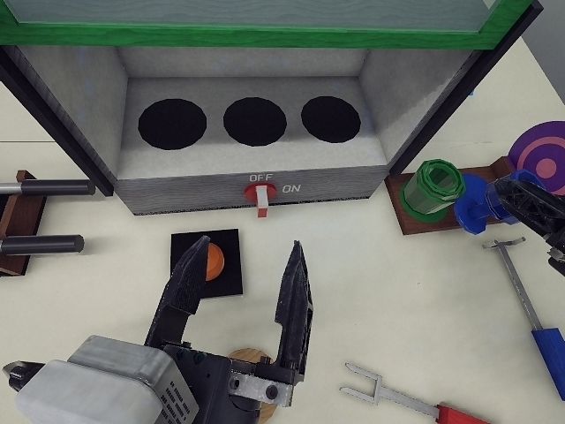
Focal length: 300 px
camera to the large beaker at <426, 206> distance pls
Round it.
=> 0.36 metres
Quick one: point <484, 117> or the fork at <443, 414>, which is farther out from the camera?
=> point <484, 117>
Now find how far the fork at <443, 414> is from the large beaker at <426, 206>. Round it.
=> 0.22 metres
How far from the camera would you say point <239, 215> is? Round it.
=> 0.37 metres
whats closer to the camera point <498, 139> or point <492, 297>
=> point <492, 297>
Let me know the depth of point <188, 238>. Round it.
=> 0.34 metres
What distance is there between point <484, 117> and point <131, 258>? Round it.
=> 0.57 metres
